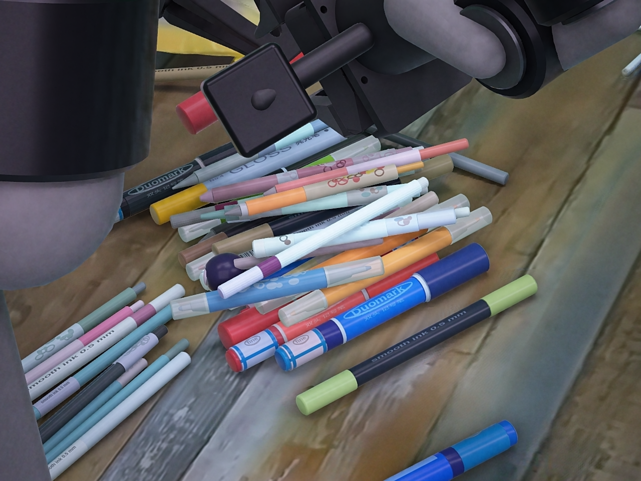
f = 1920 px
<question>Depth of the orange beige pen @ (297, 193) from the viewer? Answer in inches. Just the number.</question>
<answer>47.1</answer>
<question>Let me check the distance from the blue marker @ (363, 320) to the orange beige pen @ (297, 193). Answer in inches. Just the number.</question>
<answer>4.0</answer>
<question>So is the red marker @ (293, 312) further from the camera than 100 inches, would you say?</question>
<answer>no</answer>
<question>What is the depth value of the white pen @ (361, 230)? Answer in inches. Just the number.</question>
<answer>45.7</answer>
